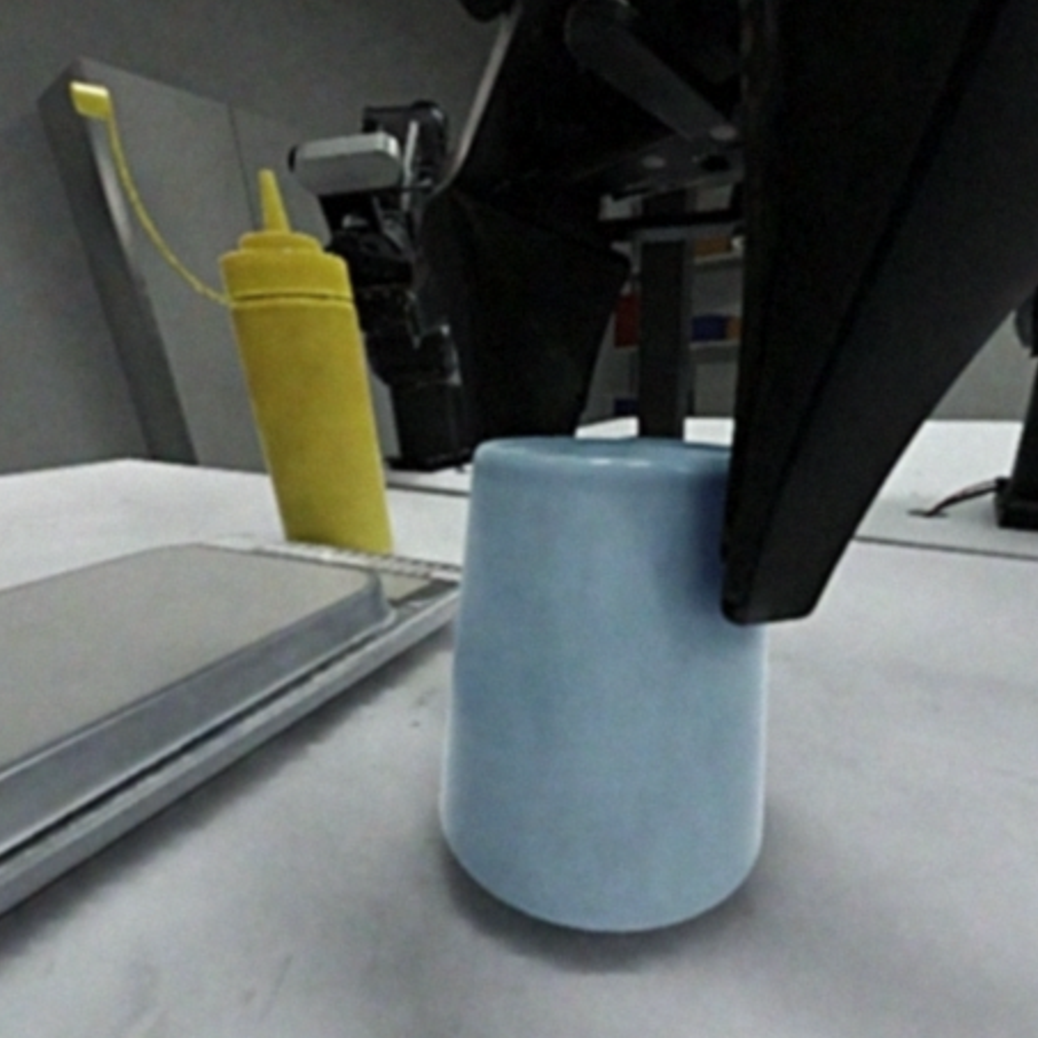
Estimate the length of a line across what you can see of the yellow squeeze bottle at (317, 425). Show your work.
Physical size ≈ 6.1 cm
Edge pixels: (259, 435), (373, 416)
Size in pixels = √((373 − 259)² + (435 − 416)²) = 116 px
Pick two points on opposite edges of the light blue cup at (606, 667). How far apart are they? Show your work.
Physical size ≈ 9.1 cm
Edge pixels: (597, 930), (614, 437)
Size in pixels = √((614 − 597)² + (930 − 437)²) = 493 px
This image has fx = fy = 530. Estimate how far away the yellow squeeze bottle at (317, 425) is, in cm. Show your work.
Depth = focal length × physical size / size in pixels = 530 × 6.1 / 116 = 27.9 cm
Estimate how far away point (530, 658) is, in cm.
8.8
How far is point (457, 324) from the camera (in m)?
0.12
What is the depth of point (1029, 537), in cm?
32.6
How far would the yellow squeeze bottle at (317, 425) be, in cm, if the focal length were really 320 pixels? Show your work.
Depth = focal length × physical size / size in pixels = 320 × 6.1 / 116 = 16.8 cm
